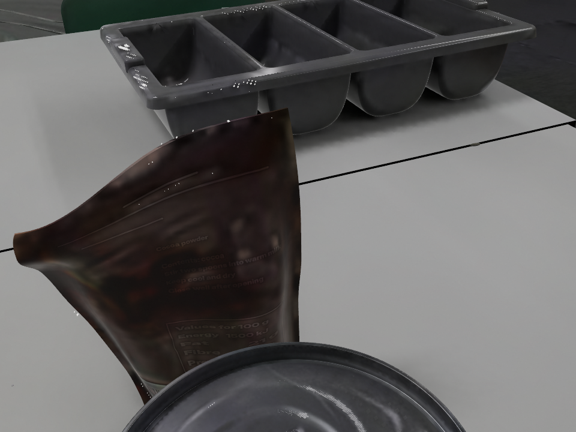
lens-to-brown pouch at (x=167, y=267) distance: 34.5 centimeters
range to pixel (x=260, y=416): 13.4 centimeters
camera depth of pixel (x=331, y=353): 14.4 centimeters
camera-to-pixel (x=494, y=138) distance: 76.3 centimeters
pixel (x=23, y=176) vs pixel (x=25, y=263) nearer: Pixel (x=25, y=263)
sensor-to-pixel (x=308, y=99) distance: 75.9 centimeters
